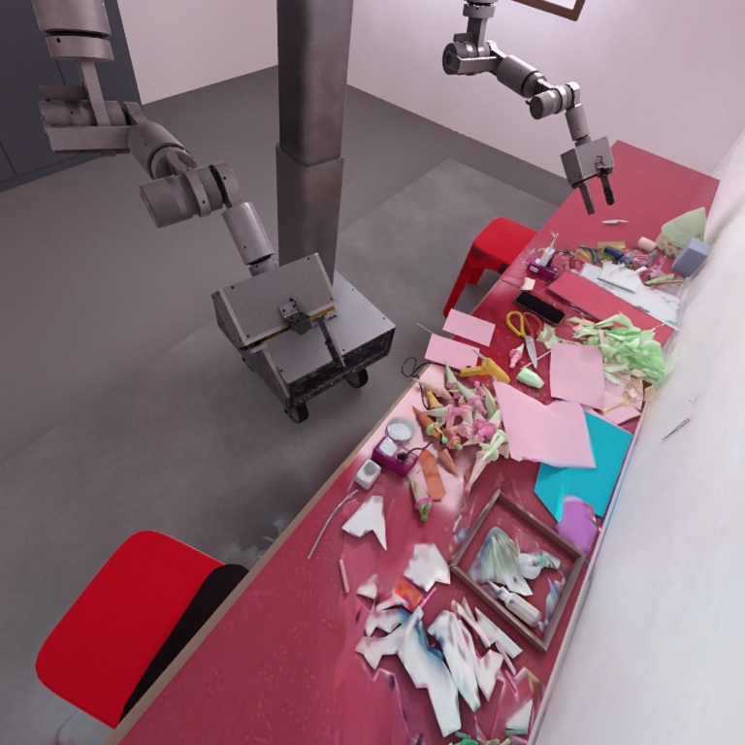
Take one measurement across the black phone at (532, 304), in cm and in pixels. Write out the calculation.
True size ≈ 16.4 cm
Endpoints: (517, 295), (561, 321)
Size in the image = sqrt((561 - 517)^2 + (321 - 295)^2) = 51 px
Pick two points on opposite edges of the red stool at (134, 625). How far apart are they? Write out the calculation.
True size ≈ 22.7 cm
Endpoints: (83, 591), (162, 644)
Size in the image = sqrt((162 - 83)^2 + (644 - 591)^2) = 95 px
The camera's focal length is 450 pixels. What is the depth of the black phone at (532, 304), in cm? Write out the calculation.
Distance from the camera = focal length * true size / size in the image = 450 * 16.4 / 51 = 144.7 cm
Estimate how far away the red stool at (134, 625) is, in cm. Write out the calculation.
Distance from the camera = focal length * true size / size in the image = 450 * 22.7 / 95 = 107.5 cm
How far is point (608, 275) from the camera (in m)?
1.656
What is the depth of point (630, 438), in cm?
122.5
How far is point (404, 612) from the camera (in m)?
0.880
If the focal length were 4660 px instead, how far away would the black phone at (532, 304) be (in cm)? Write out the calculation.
Distance from the camera = focal length * true size / size in the image = 4660 * 16.4 / 51 = 1498.5 cm
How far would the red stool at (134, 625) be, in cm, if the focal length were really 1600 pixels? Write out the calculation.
Distance from the camera = focal length * true size / size in the image = 1600 * 22.7 / 95 = 382.3 cm
